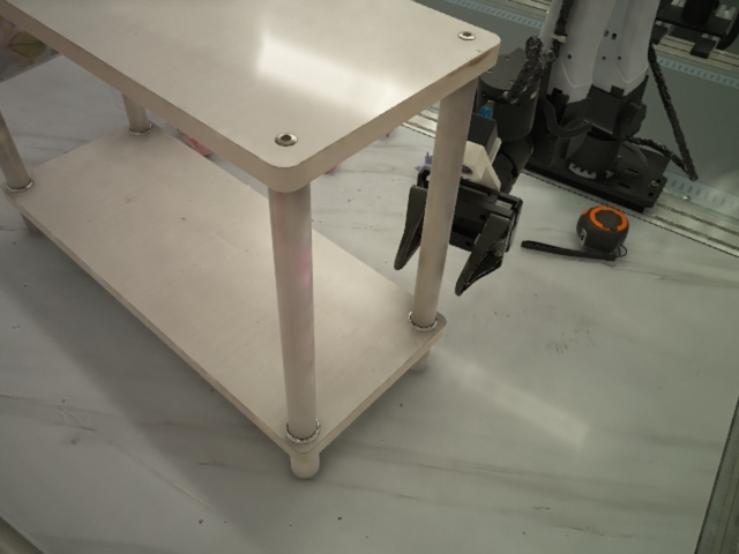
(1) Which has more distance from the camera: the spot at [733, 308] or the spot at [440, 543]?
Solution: spot at [733, 308]
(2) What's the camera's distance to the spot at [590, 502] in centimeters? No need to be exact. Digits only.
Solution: 56
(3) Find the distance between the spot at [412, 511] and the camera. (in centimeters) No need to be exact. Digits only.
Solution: 55
